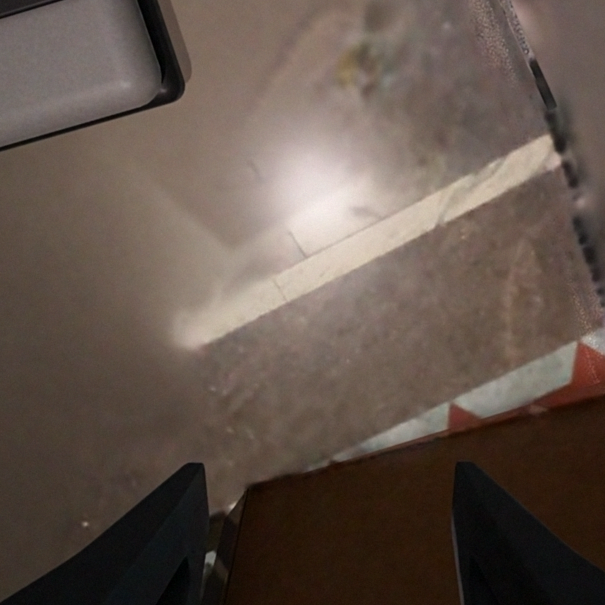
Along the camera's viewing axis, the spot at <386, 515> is 40.5 inches out.
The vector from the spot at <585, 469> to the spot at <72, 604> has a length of 39.6 inches.
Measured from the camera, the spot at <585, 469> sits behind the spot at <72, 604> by 34.8 inches.
